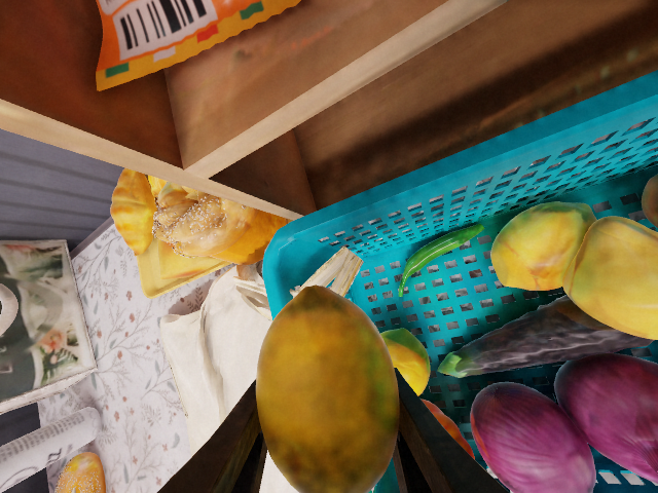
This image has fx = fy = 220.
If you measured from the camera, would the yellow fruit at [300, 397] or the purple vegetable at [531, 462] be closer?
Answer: Should be the yellow fruit.
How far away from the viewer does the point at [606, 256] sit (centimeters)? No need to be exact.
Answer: I'd say 12 cm.
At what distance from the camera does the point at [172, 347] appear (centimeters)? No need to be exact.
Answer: 30 cm, roughly.
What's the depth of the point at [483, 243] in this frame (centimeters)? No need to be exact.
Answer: Approximately 20 cm.
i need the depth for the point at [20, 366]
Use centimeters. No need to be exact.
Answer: It's 35 cm away.
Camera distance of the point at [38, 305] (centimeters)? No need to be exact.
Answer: Its depth is about 39 cm.
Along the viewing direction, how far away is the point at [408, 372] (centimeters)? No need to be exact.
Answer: Roughly 17 cm.
